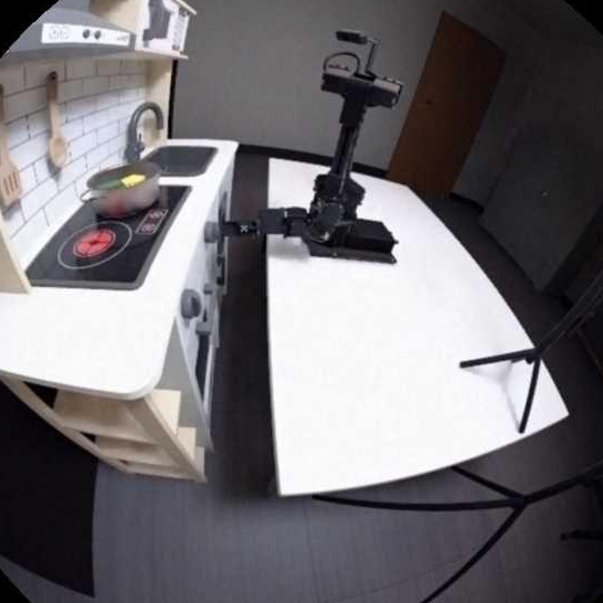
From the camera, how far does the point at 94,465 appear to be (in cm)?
49.7

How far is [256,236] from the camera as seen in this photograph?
1376 mm

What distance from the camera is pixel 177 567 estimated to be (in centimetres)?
38.4

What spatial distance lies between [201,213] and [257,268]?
81.3 cm

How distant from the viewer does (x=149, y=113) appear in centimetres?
54.8

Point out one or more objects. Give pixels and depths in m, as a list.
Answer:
- tap spout (157, 107): 0.503 m
- microwave door (167, 35): 0.352 m
- wooden spoon (55, 139): 0.240 m
- oven knob (191, 306): 0.331 m
- pot (147, 191): 0.340 m

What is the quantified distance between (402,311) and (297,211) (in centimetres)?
26.1

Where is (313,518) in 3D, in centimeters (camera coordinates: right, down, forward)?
(2.4, 54.3, 54.6)

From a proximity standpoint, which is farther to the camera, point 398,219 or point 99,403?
point 398,219

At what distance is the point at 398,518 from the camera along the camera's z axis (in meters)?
0.56

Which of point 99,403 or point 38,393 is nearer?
point 99,403

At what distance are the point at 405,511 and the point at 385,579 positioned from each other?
0.21 metres

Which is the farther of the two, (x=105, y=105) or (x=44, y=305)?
(x=105, y=105)

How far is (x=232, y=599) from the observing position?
13.92 inches

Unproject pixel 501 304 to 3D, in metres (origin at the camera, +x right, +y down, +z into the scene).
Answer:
(0.535, 0.002, 0.607)

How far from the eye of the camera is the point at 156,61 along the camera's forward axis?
44.8cm

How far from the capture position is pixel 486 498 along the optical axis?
0.60m

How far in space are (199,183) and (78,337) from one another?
362 millimetres
